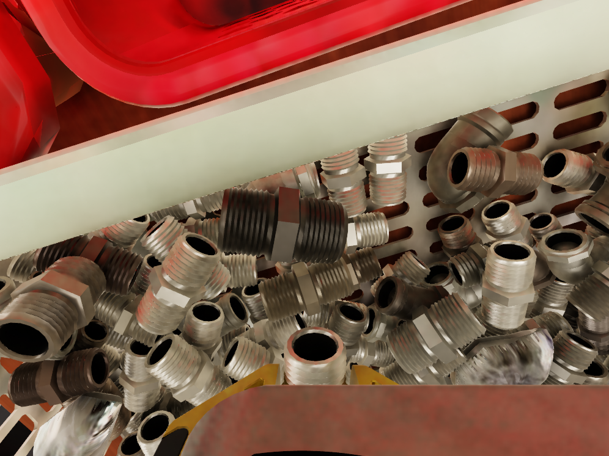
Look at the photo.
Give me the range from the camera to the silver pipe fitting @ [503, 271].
15.5 centimeters

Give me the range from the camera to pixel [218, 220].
18.0 centimeters

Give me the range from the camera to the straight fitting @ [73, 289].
12.6 centimeters

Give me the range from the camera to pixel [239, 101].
6.1 centimeters

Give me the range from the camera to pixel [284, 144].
6.5 centimeters

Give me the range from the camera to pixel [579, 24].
6.1 centimeters

